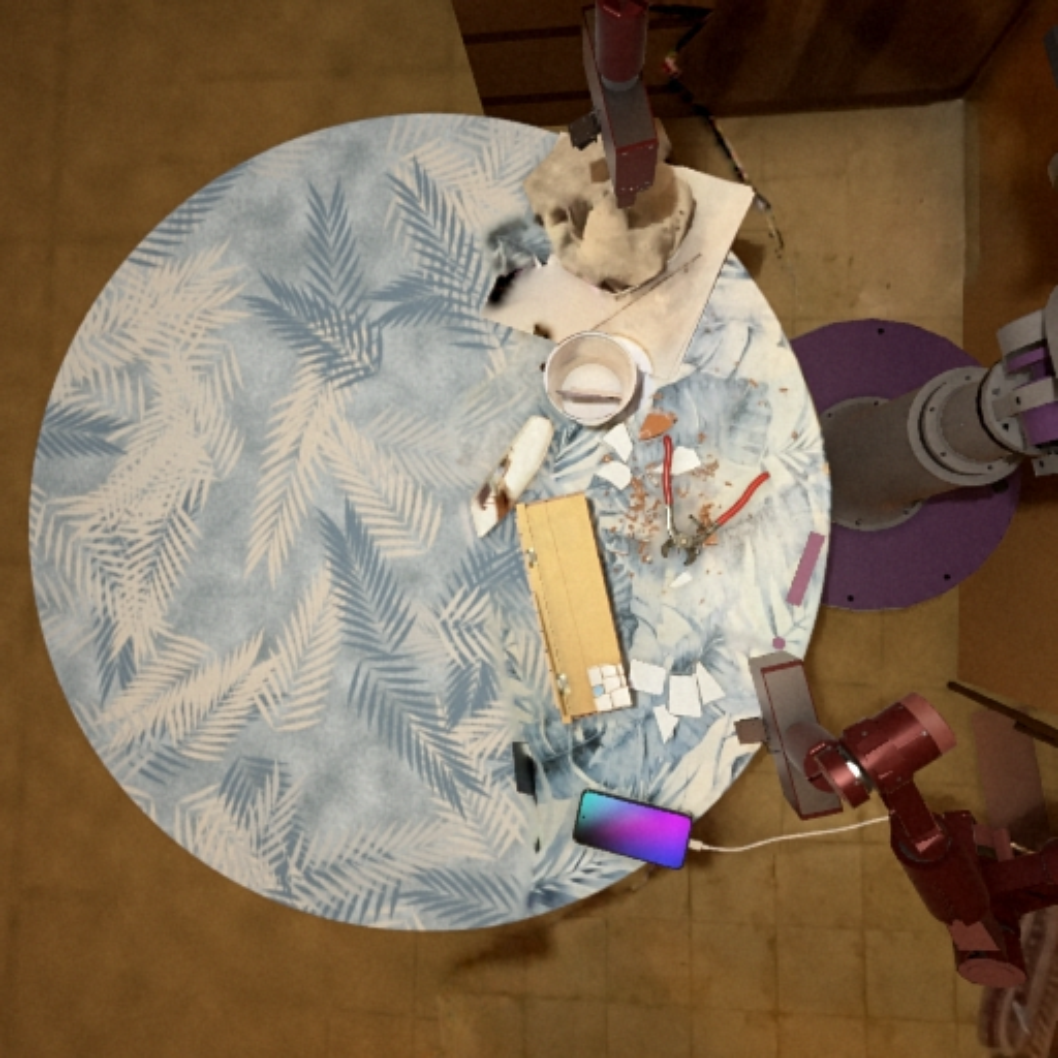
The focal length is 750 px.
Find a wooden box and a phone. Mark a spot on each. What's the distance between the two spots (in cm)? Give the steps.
Wooden box: pixel (577, 693), depth ~ 93.5 cm
Phone: pixel (637, 835), depth ~ 101.3 cm
Gap across the image ~ 22.7 cm
Depth gap = 101.3 - 93.5 = 7.8 cm
Distance = sqrt(gap across the image**2 + depth gap**2) = sqrt(22.7**2 + 7.8**2) = 24.0 cm
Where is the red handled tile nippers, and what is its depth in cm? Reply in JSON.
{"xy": [682, 540], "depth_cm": 101.0}
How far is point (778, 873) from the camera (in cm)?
169.8
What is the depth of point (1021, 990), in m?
1.611
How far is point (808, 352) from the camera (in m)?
1.437
